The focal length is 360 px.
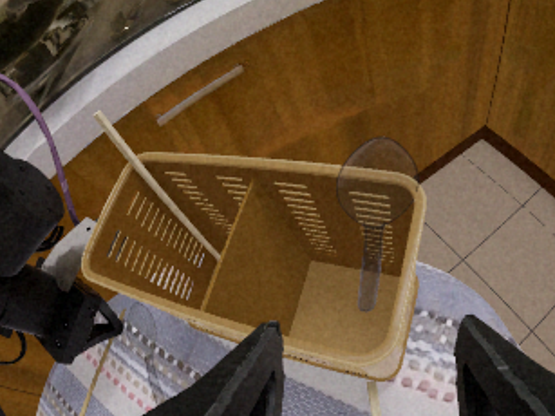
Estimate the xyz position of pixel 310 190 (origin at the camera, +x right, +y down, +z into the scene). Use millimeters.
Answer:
(18, -10, 204)

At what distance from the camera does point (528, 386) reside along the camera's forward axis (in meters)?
0.046

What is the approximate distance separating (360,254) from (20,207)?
24.0 cm

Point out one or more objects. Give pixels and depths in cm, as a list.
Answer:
- wok [13,20]: 41.9 cm
- chopstick [122,147]: 22.8 cm

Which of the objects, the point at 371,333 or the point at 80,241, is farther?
the point at 80,241

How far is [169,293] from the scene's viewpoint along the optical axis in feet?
0.951

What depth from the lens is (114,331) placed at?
1.135 feet

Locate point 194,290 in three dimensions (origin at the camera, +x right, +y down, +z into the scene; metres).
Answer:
(-0.078, 0.073, 0.321)

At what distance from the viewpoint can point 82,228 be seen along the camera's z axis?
31.3 cm

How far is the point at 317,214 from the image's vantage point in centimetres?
22.8

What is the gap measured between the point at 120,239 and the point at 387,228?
181 mm

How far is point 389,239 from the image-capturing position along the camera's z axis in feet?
0.741

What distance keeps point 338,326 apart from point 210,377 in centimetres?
22.9

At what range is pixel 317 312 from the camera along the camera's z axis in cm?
29.2

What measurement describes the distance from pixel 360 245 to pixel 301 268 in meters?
0.066

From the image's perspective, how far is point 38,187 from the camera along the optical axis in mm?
218

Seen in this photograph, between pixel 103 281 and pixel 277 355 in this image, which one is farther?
pixel 103 281

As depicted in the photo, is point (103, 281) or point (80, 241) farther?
point (80, 241)
